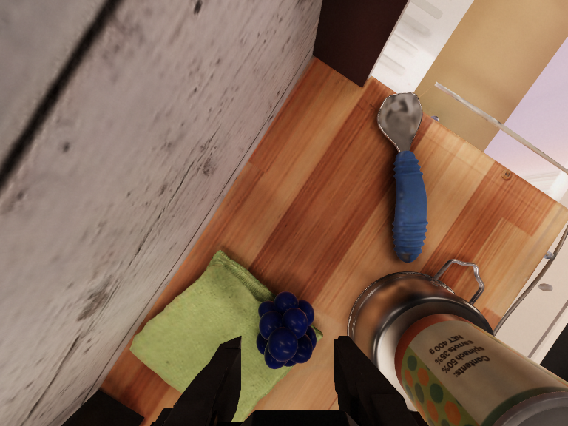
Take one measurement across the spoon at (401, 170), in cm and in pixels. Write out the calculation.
True size ~ 13.0 cm
Edges: (398, 93), (406, 262)
Apparent size = sqrt((406 - 398)**2 + (262 - 93)**2) = 169 px
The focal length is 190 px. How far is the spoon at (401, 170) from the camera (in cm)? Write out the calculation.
Distance from the camera = focal length * true size / apparent size = 190 * 13.0 / 169 = 14.6 cm
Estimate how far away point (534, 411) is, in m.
0.069
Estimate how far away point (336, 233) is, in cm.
15.5
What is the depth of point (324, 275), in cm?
15.6
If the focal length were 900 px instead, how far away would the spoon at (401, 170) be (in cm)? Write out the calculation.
Distance from the camera = focal length * true size / apparent size = 900 * 13.0 / 169 = 69.2 cm
